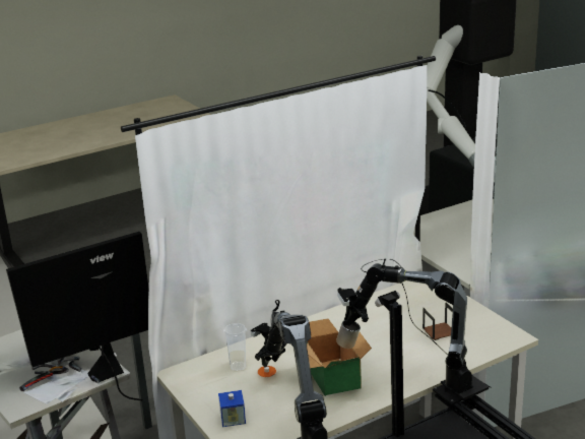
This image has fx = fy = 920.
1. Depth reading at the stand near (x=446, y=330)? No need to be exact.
About 12 feet
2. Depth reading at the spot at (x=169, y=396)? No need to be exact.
About 12 feet
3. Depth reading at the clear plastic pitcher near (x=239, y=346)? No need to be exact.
About 12 feet
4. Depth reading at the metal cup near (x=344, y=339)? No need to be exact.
About 11 feet
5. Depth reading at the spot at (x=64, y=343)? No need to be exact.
About 12 feet
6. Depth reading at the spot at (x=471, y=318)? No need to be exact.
About 13 feet
